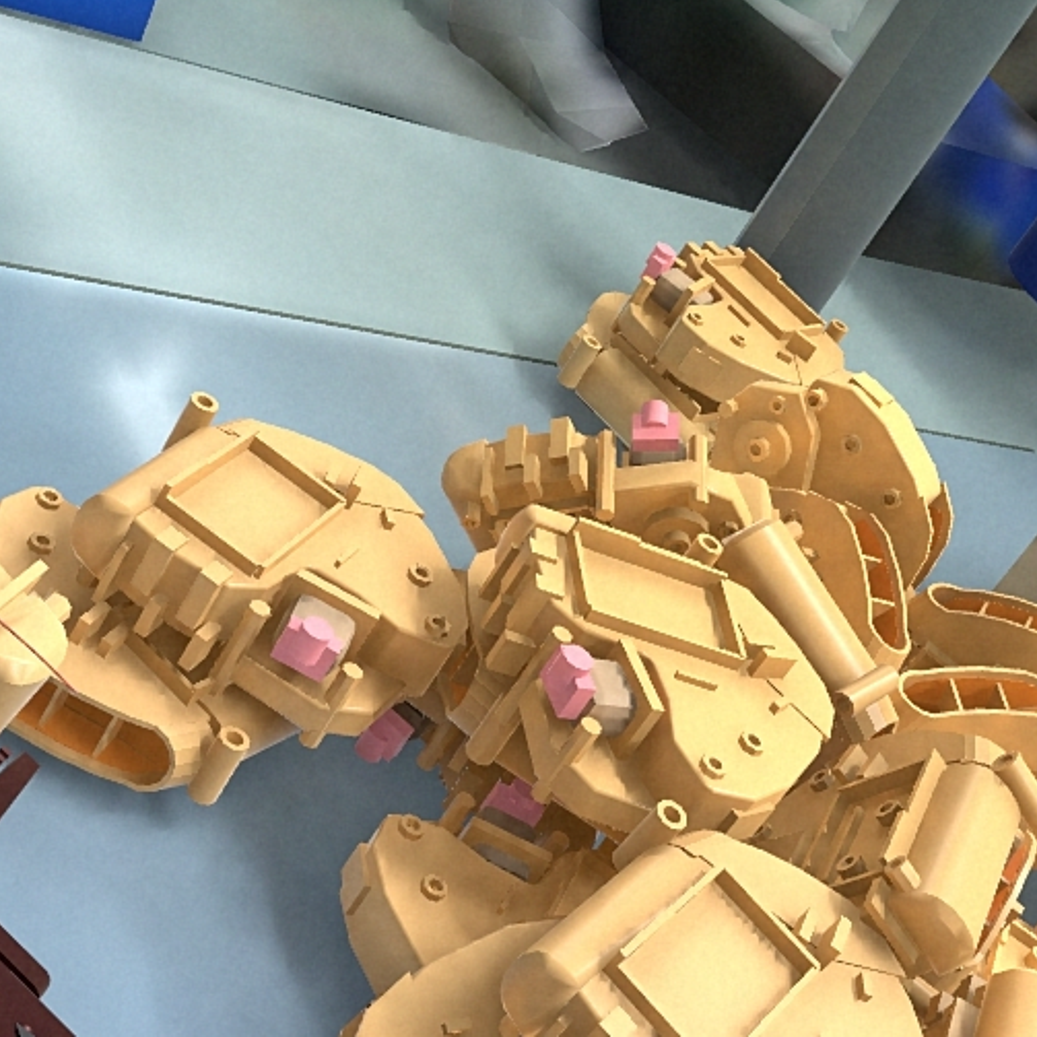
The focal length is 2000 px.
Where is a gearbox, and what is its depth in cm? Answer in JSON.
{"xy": [726, 728], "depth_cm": 42.4}
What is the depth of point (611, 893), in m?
0.373
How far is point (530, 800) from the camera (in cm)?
45.5
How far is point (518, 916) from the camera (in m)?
0.429
